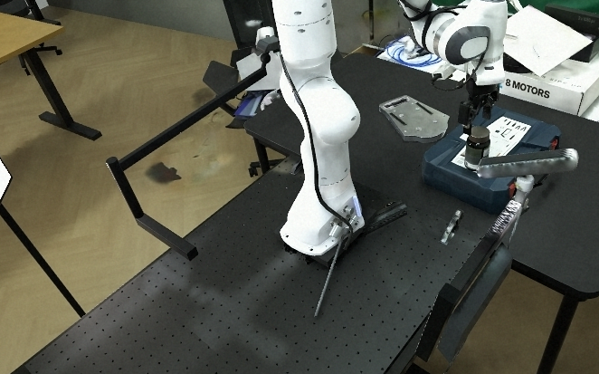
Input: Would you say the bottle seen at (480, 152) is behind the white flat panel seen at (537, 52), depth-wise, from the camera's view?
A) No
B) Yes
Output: A
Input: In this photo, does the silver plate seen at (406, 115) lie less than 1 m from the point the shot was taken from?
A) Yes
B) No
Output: B
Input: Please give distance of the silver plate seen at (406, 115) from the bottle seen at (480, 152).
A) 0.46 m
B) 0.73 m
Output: A
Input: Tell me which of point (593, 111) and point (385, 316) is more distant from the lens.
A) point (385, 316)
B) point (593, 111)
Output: B
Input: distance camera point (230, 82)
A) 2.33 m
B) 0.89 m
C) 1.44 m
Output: A
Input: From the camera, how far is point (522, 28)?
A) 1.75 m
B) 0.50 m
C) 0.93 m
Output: A
